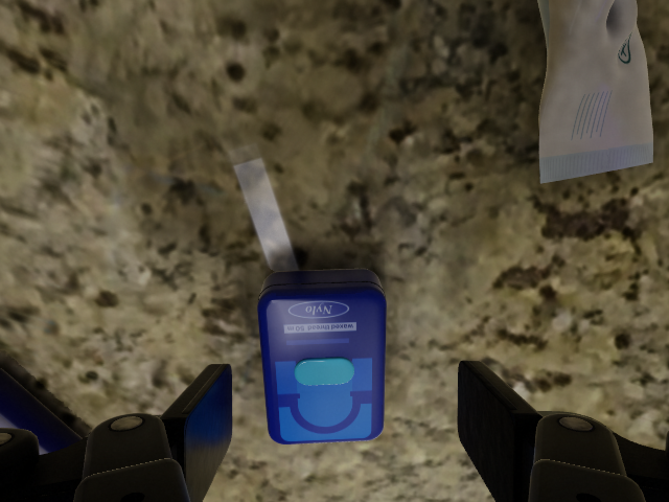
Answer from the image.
the blue dental floss box seen at [330, 402] depth estimate - 13.9cm.
camera range to the surface at [387, 441] - 17.0cm.
the surface at [656, 408] distance from viewpoint - 16.9cm.
line length the blue dental floss box seen at [330, 402] to the surface at [122, 80] - 11.3cm.
